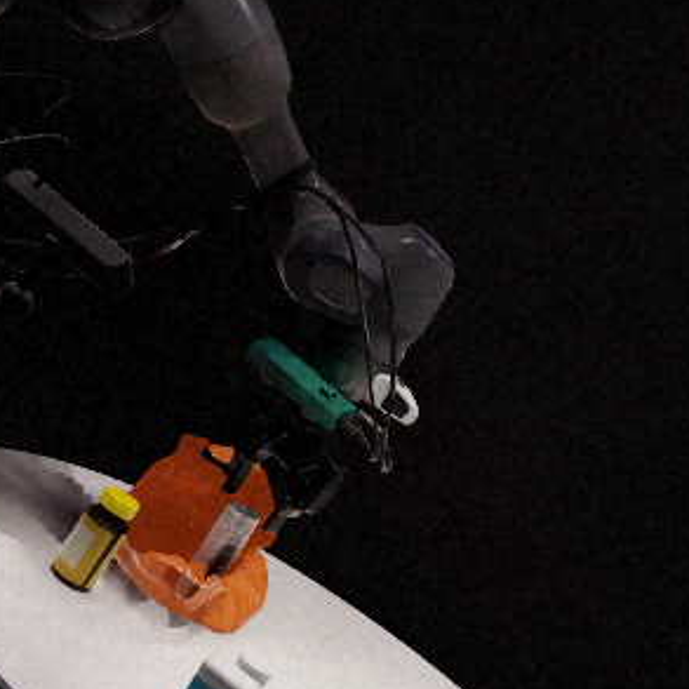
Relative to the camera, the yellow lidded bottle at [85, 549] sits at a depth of 3.90 m.
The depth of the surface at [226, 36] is 3.83 m.
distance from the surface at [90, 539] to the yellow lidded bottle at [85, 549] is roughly 0.01 m
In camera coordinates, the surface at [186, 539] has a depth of 4.24 m.
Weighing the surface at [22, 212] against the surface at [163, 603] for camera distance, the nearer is the surface at [22, 212].
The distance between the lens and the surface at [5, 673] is 3.61 m.
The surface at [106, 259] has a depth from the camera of 3.39 m.
